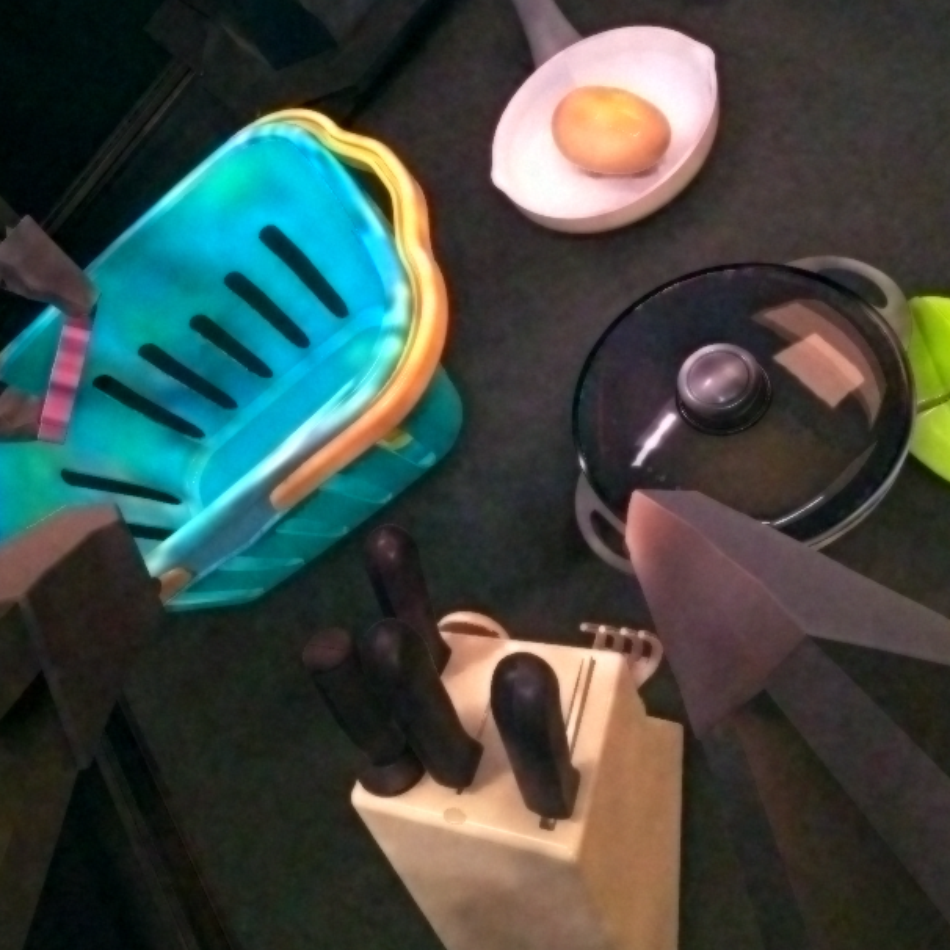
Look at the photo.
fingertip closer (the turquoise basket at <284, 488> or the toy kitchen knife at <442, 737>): toy kitchen knife
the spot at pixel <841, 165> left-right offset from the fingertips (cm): 20 to the right
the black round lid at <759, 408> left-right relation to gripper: right
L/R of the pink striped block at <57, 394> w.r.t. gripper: left
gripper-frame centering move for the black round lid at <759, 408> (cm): 12 to the right and 6 down
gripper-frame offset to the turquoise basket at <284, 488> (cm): 5 to the left, 9 down and 16 forward
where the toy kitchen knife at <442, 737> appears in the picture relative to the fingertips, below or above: below
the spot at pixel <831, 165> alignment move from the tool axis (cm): 20 to the right and 0 up
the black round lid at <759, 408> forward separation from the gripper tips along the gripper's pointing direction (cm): 15
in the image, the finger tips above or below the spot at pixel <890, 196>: below
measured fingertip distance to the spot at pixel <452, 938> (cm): 23
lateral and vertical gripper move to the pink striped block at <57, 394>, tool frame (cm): 12 to the left and 5 down
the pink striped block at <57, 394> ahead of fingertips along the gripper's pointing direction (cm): 14
